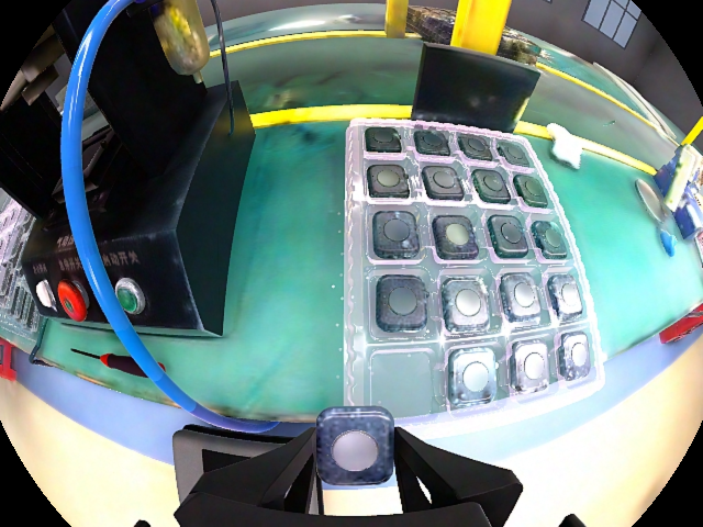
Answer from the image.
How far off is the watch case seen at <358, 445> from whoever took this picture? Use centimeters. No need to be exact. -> 11 cm from the camera.
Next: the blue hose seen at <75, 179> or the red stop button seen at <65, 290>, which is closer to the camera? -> The blue hose is the nearer one.
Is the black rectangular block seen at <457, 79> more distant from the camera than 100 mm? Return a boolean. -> True
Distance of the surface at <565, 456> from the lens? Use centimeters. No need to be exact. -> Roughly 65 cm from the viewpoint.
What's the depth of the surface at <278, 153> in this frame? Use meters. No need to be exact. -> Somewhere near 0.28 m.
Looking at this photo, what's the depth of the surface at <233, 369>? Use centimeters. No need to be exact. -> 18 cm, roughly.
